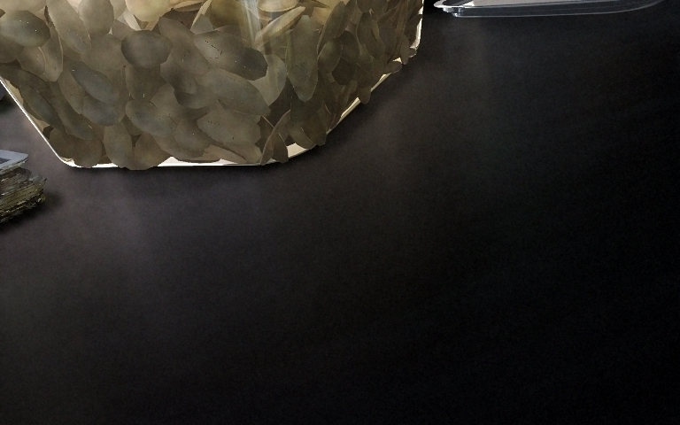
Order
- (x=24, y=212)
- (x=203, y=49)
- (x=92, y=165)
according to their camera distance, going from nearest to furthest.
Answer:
1. (x=203, y=49)
2. (x=24, y=212)
3. (x=92, y=165)

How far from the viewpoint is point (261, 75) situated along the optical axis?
5.27 inches

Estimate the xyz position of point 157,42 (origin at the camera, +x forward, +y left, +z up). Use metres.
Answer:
(0.135, 0.044, 0.041)

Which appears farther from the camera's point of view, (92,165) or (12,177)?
(92,165)

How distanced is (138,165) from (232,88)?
47mm

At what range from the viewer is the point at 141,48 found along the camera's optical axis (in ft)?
0.449

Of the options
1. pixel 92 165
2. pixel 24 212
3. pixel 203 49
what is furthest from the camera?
pixel 92 165

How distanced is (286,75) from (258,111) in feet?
0.037

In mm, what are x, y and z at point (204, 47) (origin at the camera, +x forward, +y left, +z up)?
(131, 32, 39)

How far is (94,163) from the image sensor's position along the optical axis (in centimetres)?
17.2

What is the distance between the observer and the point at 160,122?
0.151 meters

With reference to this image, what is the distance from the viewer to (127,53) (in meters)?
0.140

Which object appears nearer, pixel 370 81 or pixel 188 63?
pixel 188 63

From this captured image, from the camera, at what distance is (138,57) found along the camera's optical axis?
5.47 inches

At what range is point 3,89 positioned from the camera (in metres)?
0.344

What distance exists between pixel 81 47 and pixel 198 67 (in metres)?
0.035

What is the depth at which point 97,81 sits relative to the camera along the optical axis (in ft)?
0.491

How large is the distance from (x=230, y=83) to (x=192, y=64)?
0.034 ft

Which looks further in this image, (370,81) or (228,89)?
(370,81)

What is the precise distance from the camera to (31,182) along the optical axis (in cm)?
14.8

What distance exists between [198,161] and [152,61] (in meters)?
0.030

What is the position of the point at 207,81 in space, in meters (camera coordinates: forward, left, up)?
(0.137, 0.033, 0.032)

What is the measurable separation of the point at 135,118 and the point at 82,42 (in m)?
0.023
